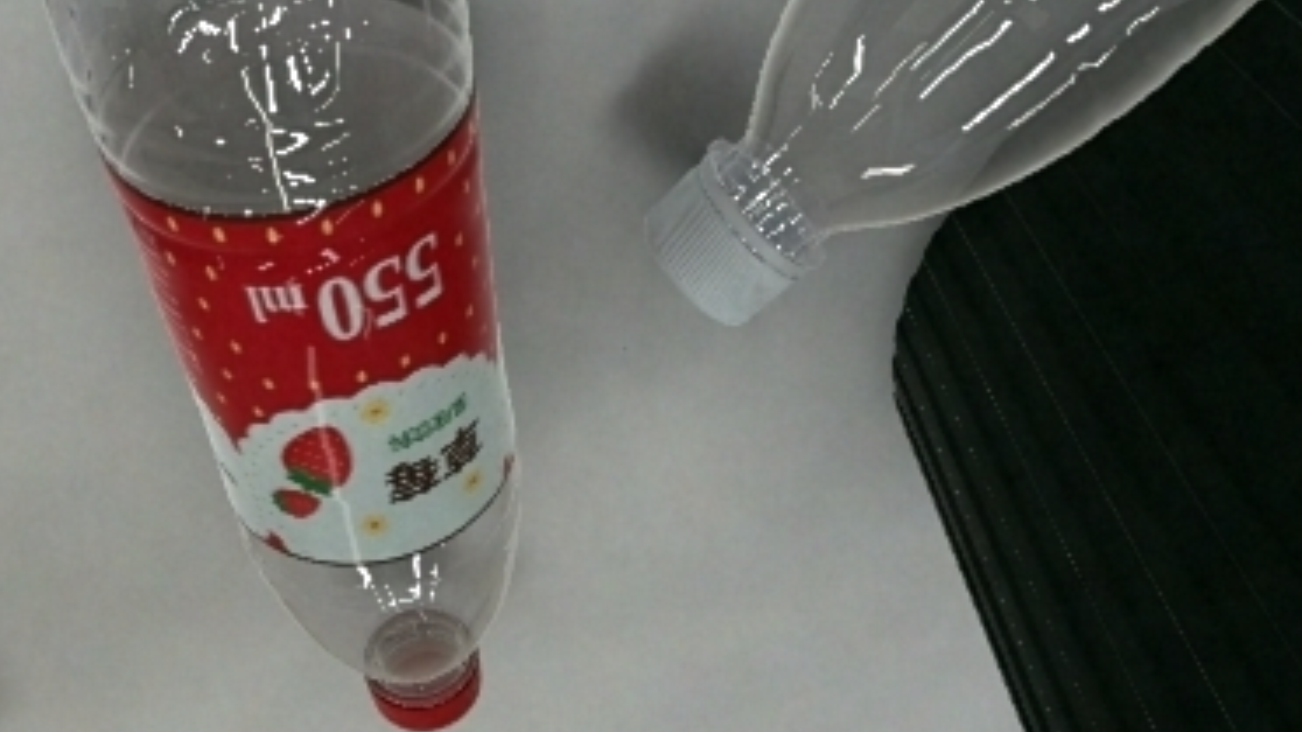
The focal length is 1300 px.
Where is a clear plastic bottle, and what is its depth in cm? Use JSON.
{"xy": [320, 348], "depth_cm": 22.0}
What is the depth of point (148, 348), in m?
0.296
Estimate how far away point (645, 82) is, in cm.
26.8
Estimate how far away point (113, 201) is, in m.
0.265
